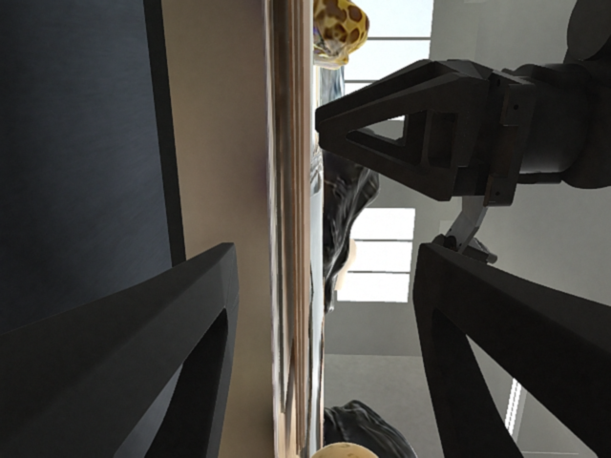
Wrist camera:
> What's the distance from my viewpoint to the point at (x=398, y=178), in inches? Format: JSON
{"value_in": 10.2}
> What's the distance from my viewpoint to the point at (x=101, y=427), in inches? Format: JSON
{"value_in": 1.5}
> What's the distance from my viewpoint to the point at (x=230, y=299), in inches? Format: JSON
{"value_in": 3.5}
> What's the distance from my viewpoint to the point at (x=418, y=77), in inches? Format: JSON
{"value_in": 11.1}
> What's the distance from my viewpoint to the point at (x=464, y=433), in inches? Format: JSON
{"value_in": 2.9}
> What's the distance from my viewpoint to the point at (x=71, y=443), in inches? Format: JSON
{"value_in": 1.3}
